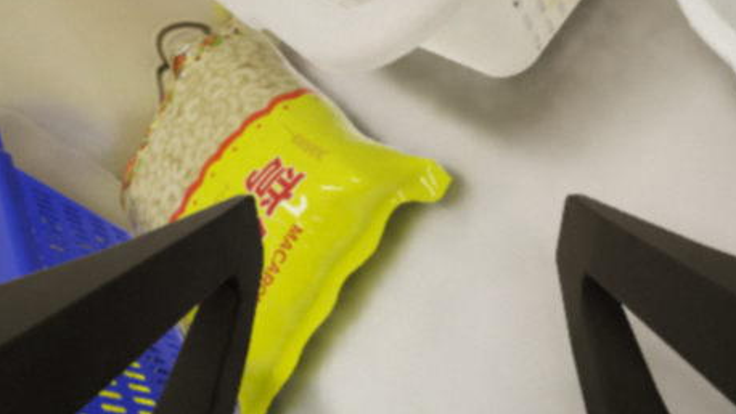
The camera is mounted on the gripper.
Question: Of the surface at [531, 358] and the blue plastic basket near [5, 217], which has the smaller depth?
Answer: The surface at [531, 358]

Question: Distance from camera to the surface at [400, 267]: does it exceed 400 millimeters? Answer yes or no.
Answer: No

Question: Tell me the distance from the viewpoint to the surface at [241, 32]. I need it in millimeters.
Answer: Around 311 millimeters

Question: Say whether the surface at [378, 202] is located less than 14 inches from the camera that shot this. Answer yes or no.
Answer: Yes

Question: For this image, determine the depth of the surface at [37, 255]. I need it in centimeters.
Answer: Around 22.2 centimeters

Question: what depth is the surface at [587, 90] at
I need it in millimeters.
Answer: Around 210 millimeters

